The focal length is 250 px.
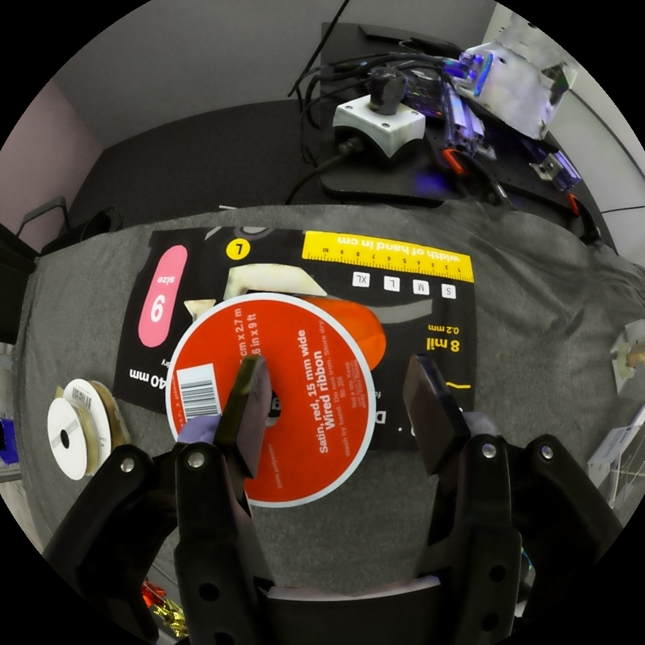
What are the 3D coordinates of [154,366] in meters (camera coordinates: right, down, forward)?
(-0.108, 0.029, 0.135)

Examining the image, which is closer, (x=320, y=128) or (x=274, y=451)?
(x=274, y=451)

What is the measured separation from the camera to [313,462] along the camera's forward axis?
96 mm

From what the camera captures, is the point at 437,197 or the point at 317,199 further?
the point at 317,199

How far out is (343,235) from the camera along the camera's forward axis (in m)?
0.154

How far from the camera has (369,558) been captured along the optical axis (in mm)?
150

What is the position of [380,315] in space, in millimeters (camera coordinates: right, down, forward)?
(33, -4, 141)

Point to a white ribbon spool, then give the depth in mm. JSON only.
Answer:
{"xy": [83, 457], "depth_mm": 127}

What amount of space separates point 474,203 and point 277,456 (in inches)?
11.44

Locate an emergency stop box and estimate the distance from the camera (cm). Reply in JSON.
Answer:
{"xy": [391, 122], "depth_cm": 19.0}

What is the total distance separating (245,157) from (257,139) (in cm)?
18.0

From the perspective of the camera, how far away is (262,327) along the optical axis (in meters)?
0.107

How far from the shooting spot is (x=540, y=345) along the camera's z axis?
0.194m

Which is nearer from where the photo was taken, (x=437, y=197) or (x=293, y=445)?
(x=293, y=445)

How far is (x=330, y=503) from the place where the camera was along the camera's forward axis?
0.541 feet

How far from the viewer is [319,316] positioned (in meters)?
0.107

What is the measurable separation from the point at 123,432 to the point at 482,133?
49.6cm

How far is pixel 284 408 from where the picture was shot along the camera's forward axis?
10.1 cm

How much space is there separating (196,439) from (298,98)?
515 millimetres
